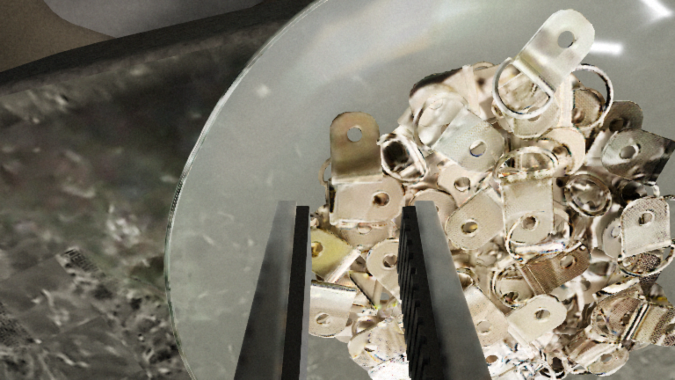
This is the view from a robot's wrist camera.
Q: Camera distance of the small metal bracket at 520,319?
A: 174 millimeters
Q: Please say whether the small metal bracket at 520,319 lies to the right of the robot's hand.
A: yes
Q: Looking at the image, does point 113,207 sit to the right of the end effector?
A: no
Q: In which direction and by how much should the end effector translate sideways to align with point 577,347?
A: right: 74 millimeters
